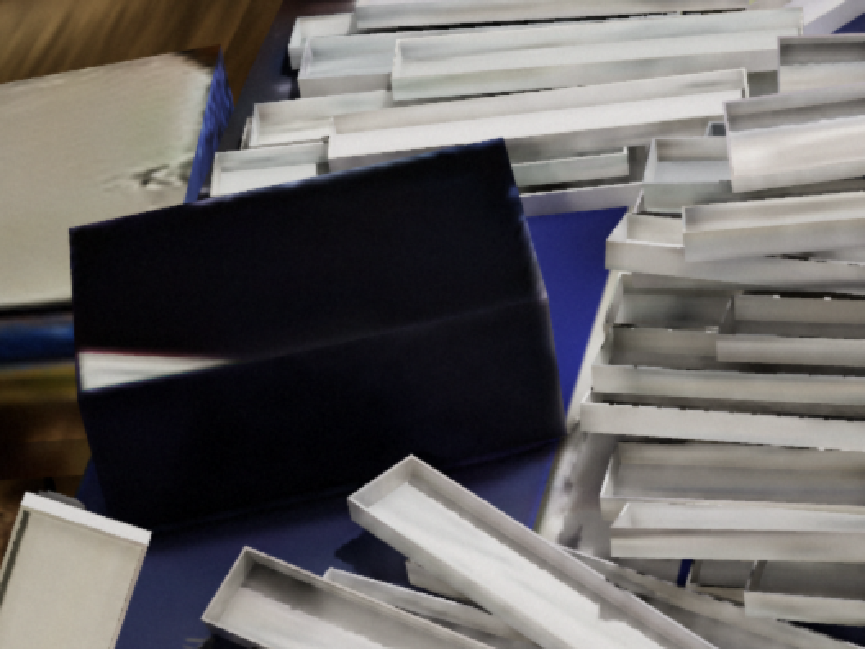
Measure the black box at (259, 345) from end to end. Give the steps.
Physical size ~ 30.2 cm
Edge pixels: (77, 384), (545, 285)
Size in pixels = sqrt((545 - 77)**2 + (384 - 285)**2) = 478 px
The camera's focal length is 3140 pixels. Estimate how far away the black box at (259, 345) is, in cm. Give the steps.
Depth = focal length * physical size / size in pixels = 3140 * 30.2 / 478 = 198.4 cm
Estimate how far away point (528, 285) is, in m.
1.984
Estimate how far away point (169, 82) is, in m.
2.753
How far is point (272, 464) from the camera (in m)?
2.023
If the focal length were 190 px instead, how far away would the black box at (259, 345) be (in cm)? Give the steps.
Depth = focal length * physical size / size in pixels = 190 * 30.2 / 478 = 12.0 cm
